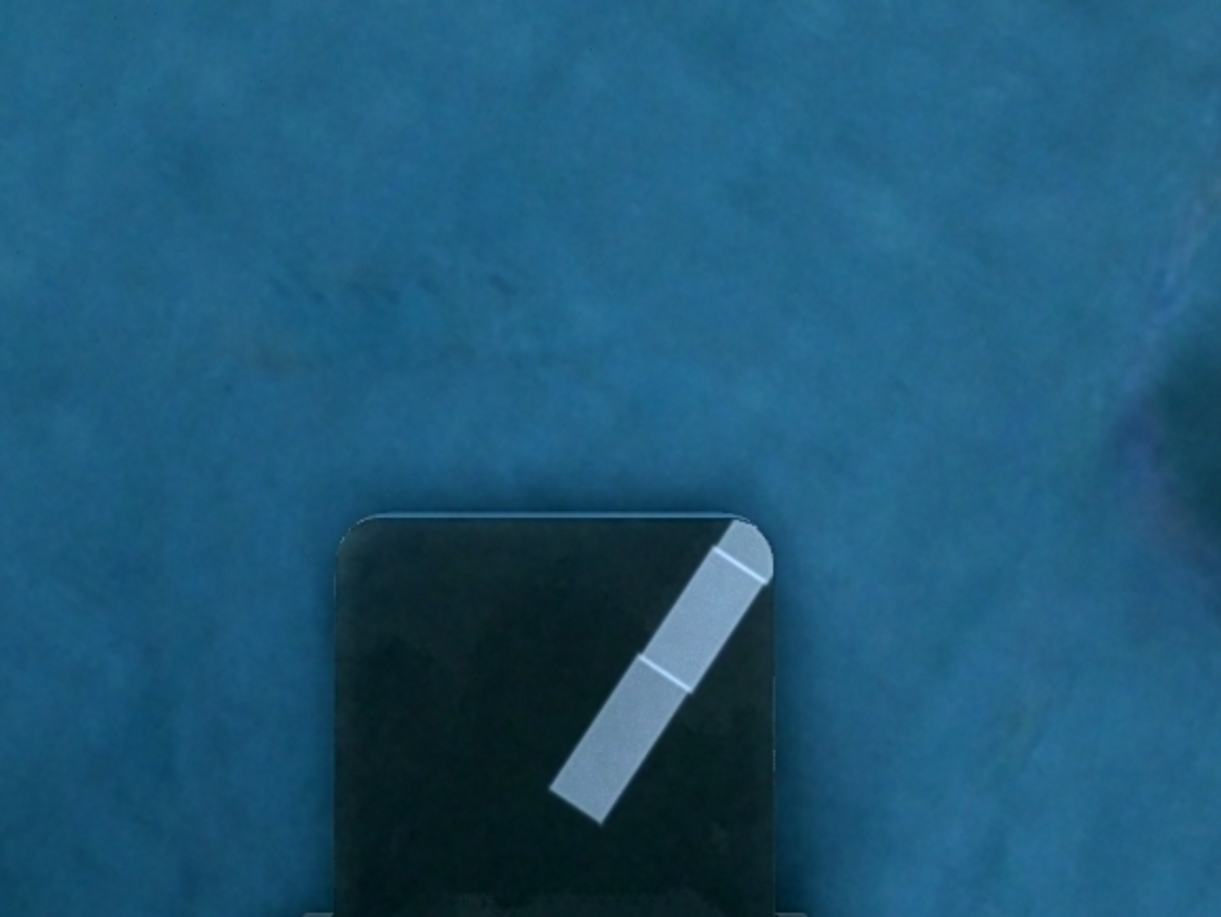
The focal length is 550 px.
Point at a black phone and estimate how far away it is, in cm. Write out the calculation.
Position in the image: (620, 717)
Opposite edges: (334, 806), (775, 806)
Size in the image = 775 − 334 = 441 px
Physical size ≈ 7.2 cm
Depth = focal length × physical size ÷ size in the image = 550 × 7.2 ÷ 441 = 9.0 cm
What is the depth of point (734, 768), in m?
0.090
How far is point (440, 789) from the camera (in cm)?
9.0
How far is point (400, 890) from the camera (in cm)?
9.0
